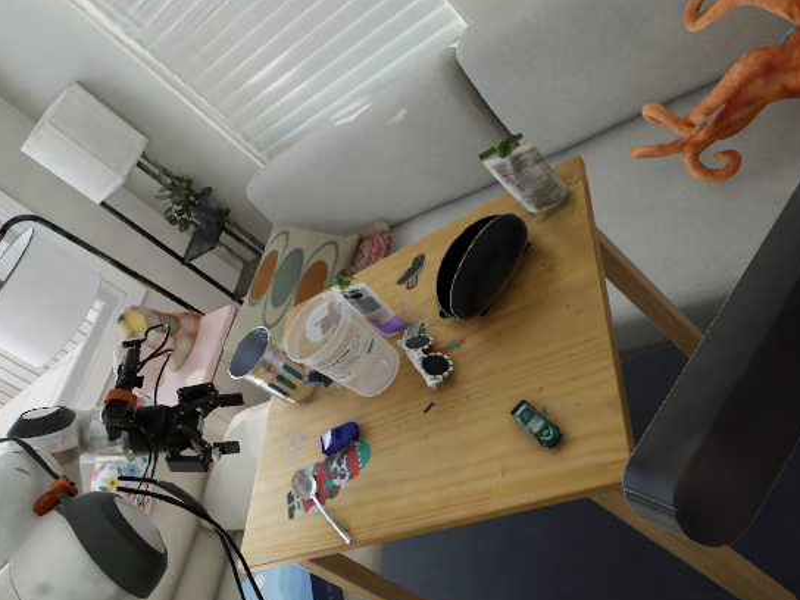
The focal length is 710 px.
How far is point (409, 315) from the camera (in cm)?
110.2
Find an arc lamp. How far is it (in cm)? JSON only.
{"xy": [16, 309], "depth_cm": 209.3}
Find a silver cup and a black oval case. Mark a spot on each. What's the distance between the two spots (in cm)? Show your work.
Silver cup: at (275, 369), depth ≈ 112.9 cm
Black oval case: at (463, 283), depth ≈ 94.2 cm
Gap across the image ≈ 28.8 cm
Depth gap = 112.9 − 94.2 = 18.7 cm
Distance = √(gap across the image² + depth gap²) = √(28.8² + 18.7²) = 34.3 cm
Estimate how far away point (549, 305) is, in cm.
90.5
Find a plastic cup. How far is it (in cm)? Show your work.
Position in the image: (363, 359)
Edge pixels: (297, 317), (398, 368)
Size in the image = √((398 − 297)² + (368 − 317)²) = 113 px
True size ≈ 16.7 cm
Depth = focal length × true size / size in the image = 710 × 16.7 / 113 = 104.9 cm
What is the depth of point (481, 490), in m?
0.824
